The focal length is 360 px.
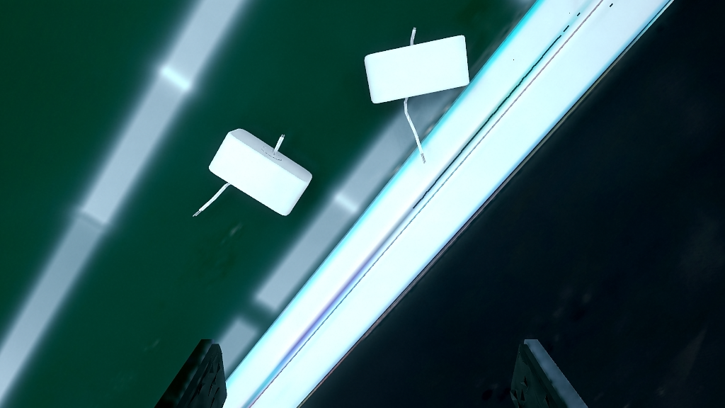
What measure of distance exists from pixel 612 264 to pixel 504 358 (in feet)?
0.250

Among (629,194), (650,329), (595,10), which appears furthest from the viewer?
(650,329)

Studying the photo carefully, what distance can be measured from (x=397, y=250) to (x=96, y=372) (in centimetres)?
18.6

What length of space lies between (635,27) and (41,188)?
27.5 cm

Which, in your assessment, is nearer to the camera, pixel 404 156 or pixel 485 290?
pixel 404 156

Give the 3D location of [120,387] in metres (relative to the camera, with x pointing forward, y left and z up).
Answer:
(0.210, 0.140, -0.106)

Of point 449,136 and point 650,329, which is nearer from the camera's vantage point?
point 449,136

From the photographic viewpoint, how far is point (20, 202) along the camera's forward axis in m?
0.176

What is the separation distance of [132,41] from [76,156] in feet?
0.197

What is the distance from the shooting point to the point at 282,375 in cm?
20.5

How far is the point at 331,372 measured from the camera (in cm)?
20.8

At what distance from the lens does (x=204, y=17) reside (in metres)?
0.151

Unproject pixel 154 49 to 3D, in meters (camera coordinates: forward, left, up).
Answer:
(0.155, 0.088, 0.066)

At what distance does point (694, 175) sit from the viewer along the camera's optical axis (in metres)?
0.174

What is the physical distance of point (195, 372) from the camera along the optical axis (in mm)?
104

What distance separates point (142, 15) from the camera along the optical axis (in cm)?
15.1

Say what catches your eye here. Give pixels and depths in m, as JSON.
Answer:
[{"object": "white belt rail", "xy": [352, 251], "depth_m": 0.182}, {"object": "white box", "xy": [249, 176], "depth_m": 0.150}]

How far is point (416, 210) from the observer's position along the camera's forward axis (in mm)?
175
